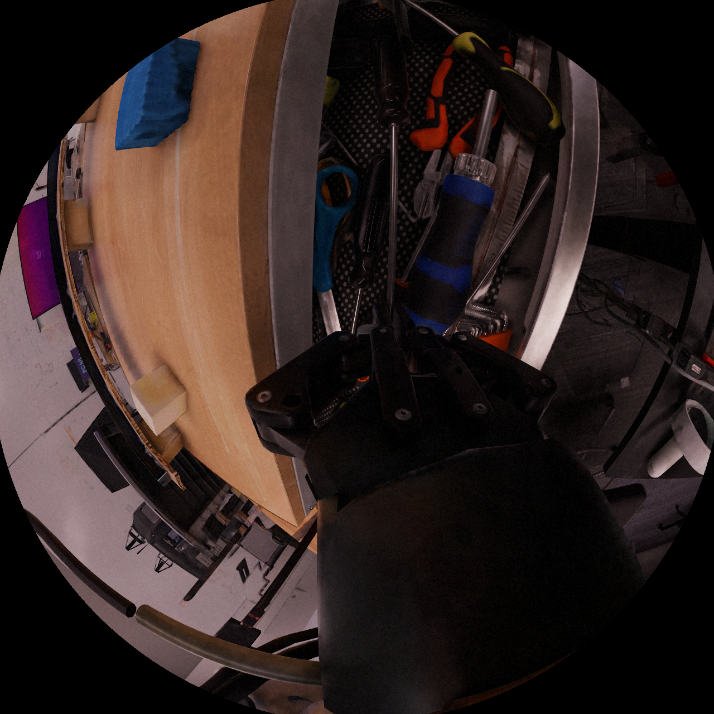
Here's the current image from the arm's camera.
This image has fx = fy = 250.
The camera sees the long curved strip near x=160, y=447 at a depth of 266 millimetres.
The camera sees the black screwdriver near x=391, y=116 at a depth of 100 millimetres.
The camera sees the orange handled pliers near x=427, y=133 at a depth of 116 millimetres.
